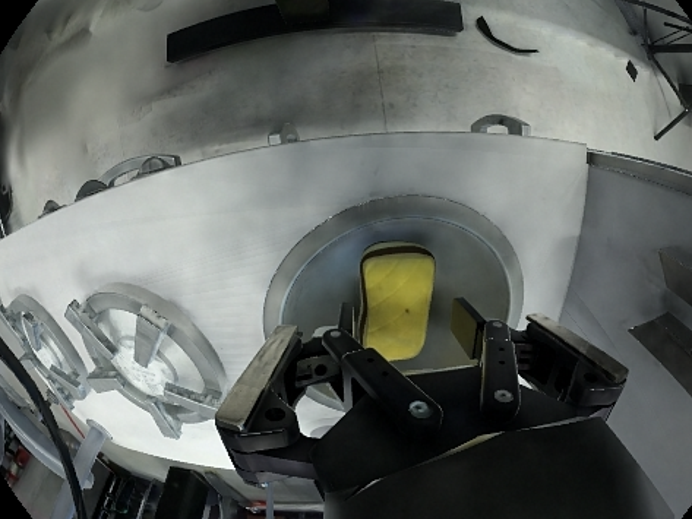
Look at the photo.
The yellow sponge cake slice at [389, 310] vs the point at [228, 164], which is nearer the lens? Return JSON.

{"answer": "point at [228, 164]"}

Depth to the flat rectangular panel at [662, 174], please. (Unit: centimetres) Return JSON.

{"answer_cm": 7.0}

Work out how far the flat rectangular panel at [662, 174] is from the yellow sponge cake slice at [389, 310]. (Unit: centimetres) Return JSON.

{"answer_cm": 17.7}

